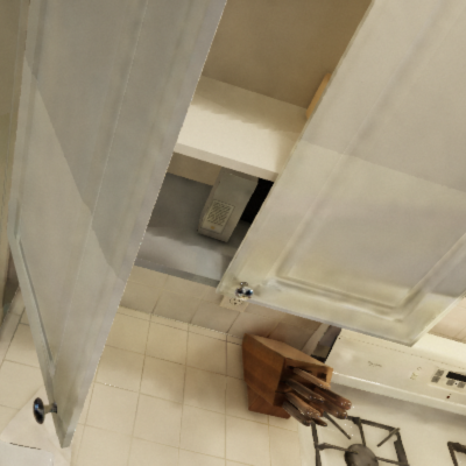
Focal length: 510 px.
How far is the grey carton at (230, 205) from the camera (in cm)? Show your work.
True span ≈ 7.2 cm
Endpoints: (208, 196), (243, 211)
Span in the image = sqrt((243 - 208)^2 + (211 - 196)^2) = 38 px
Depth = focal length * true span / span in the image = 510 * 7.2 / 38 = 96.6 cm
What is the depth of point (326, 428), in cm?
133.4
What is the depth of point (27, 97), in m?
0.637
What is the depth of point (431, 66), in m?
0.595
